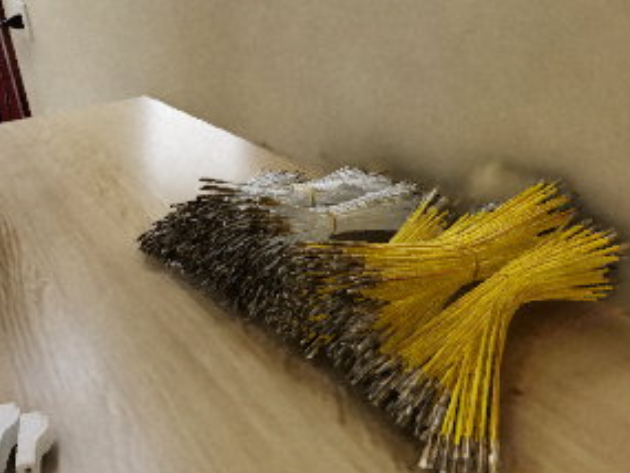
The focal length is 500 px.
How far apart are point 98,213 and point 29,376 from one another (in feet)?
0.55

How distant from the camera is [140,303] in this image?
25.3 centimetres

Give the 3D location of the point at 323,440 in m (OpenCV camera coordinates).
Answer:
(0.001, 0.078, 0.186)

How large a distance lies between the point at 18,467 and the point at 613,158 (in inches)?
10.99

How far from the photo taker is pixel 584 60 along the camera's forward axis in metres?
0.26

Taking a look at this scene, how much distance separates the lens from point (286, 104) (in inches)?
16.92

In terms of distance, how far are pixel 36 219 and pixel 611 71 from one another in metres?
0.34

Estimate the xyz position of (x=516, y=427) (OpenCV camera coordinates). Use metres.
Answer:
(0.072, 0.074, 0.200)

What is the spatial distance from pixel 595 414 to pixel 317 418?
10.6 centimetres

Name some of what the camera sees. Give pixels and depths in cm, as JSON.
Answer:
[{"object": "wired connector", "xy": [3, 421], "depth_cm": 16.6}]

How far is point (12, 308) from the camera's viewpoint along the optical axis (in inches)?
9.57

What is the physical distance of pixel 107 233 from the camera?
0.32 meters

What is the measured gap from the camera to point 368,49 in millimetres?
349

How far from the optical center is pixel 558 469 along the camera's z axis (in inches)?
7.27

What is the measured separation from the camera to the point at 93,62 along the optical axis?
77.3 cm
